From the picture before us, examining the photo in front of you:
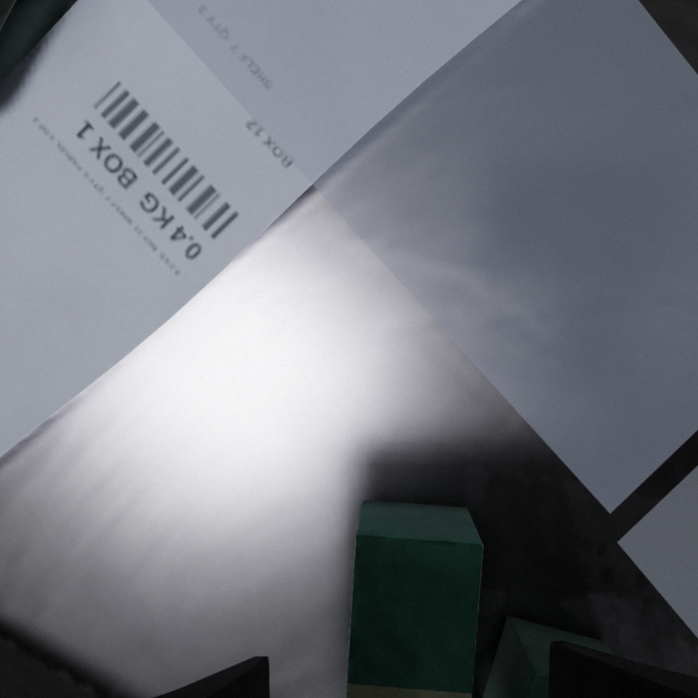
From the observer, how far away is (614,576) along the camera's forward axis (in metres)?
0.161

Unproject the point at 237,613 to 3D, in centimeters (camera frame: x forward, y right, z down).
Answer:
(16.8, -3.3, 7.9)

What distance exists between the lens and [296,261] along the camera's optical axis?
0.166 m

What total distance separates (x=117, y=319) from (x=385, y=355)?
0.077m

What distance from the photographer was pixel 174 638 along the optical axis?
169 millimetres

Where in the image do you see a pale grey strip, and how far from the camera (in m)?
(580,109), 0.155 m

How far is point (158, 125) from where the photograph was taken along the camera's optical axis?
0.546 feet

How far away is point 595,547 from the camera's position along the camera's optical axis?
0.161 m

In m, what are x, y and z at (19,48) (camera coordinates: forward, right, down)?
(0.170, -0.091, -0.083)

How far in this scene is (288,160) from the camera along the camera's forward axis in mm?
164

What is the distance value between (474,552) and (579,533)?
48mm

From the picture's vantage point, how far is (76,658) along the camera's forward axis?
17.1cm

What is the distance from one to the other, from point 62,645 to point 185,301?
11.0cm

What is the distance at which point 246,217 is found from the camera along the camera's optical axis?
165 mm

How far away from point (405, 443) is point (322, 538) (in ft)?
0.122
